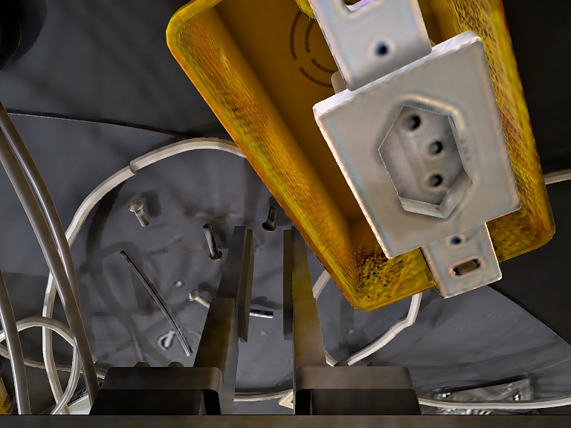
1. Distance of the dark screw at <273, 210> from the gripper fingertips? Use millimeters. Answer in a sentence.
The dark screw at <273, 210> is located 13 millimetres from the end effector's fingertips.
2. Measure how far the spot at pixel <558, 267> is from the gripper's fingertips. Use millimeters. Answer in a sentence.
Right now, the spot at pixel <558, 267> is 132 millimetres from the gripper tips.
3. What is the remaining forward travel for the fingers to reach the spot at pixel <4, 276>? Use millimeters. Answer in a sentence.
The spot at pixel <4, 276> lies ahead of the gripper tips, along the gripper axis, by 14 millimetres.
